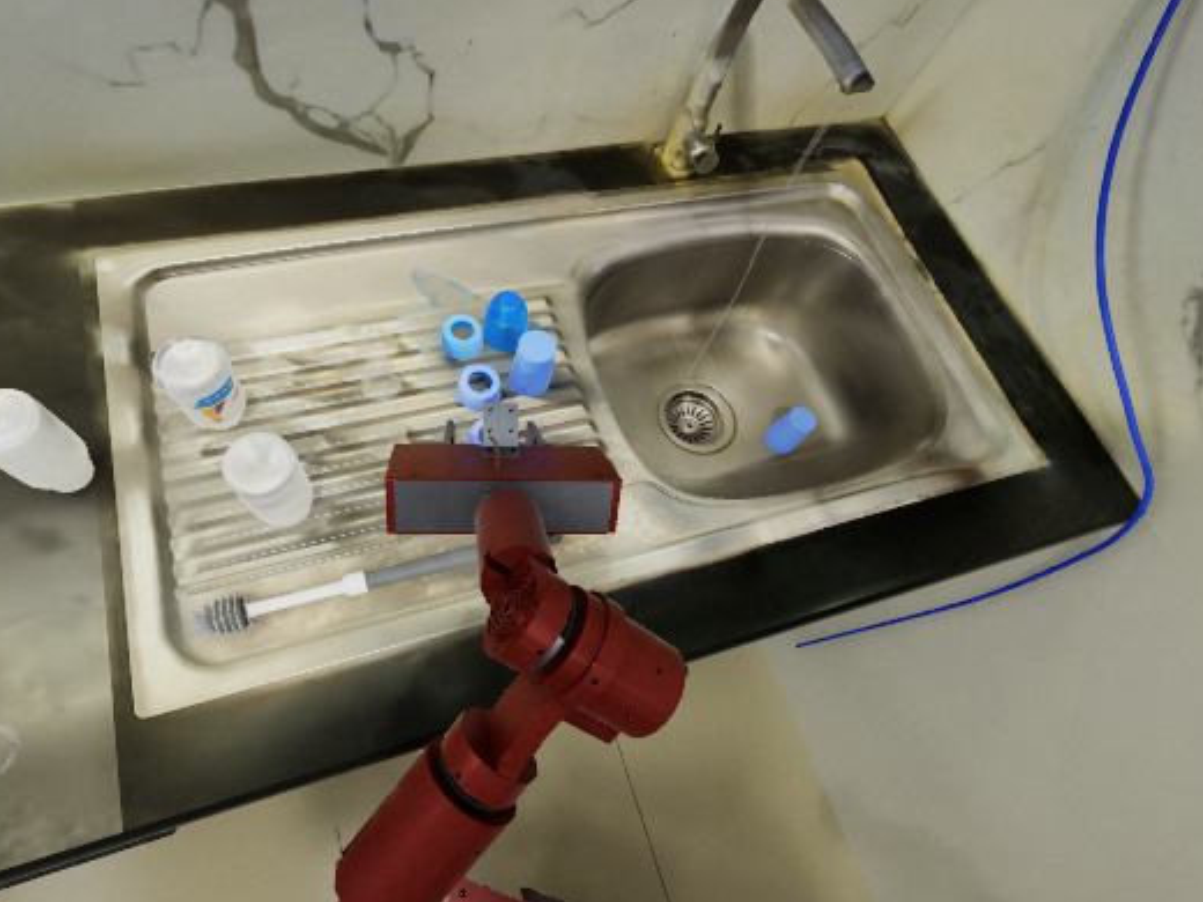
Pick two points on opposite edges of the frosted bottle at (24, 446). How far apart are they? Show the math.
Actual span ≈ 5.8 cm
Opposite edges: (7, 473), (48, 411)
Span in the image = √((48 - 7)² + (473 - 411)²) = 74 px
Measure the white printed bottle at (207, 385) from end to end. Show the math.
Actual span ≈ 8.6 cm
Opposite edges: (167, 342), (239, 420)
Span in the image = √((239 - 167)² + (420 - 342)²) = 106 px
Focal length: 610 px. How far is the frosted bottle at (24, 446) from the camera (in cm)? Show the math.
Depth = focal length × actual span / span in the image = 610 × 5.8 / 74 = 47.8 cm
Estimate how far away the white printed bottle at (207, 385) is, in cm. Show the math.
Depth = focal length × actual span / span in the image = 610 × 8.6 / 106 = 49.5 cm
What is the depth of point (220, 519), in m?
0.543
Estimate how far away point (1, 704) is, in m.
0.463
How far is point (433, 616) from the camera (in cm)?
52.7
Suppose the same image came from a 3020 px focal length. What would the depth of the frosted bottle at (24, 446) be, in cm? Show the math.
Depth = focal length × actual span / span in the image = 3020 × 5.8 / 74 = 236.7 cm
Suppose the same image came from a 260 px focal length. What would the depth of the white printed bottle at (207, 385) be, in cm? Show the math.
Depth = focal length × actual span / span in the image = 260 × 8.6 / 106 = 21.1 cm
